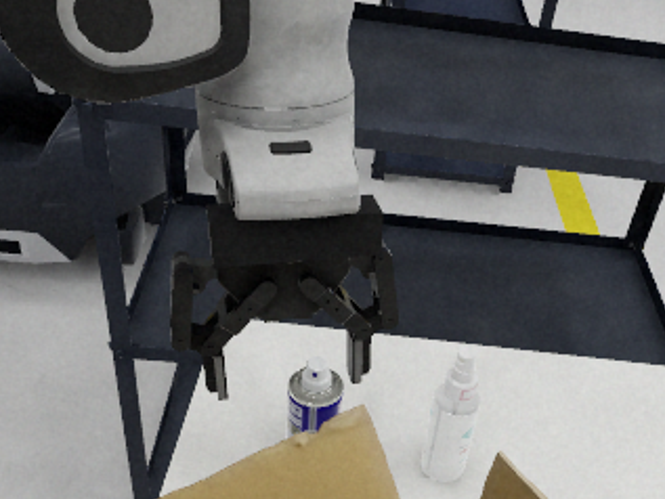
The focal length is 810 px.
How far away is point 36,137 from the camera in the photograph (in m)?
2.026

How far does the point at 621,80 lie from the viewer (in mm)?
1127

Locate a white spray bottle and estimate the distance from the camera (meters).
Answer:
(454, 447), 0.659 meters

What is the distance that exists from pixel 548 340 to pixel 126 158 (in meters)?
0.922

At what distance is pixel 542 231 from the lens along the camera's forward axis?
1.398 meters

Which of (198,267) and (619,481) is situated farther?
(619,481)

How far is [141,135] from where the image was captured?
1.696 m

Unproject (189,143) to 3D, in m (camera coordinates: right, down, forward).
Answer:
(-0.321, -0.239, 1.975)

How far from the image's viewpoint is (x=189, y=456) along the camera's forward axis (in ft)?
2.296

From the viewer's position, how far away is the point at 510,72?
43.76 inches

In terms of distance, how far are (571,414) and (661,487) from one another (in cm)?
11.0

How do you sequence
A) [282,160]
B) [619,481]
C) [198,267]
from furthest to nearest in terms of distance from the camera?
[619,481], [198,267], [282,160]

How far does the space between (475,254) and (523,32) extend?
1.190 ft

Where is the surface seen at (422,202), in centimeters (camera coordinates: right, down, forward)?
(24.5, -12.2, 216.2)

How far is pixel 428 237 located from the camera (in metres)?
1.389

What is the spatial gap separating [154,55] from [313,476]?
21.4cm

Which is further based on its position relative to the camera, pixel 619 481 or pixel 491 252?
pixel 491 252

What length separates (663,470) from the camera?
27.87 inches
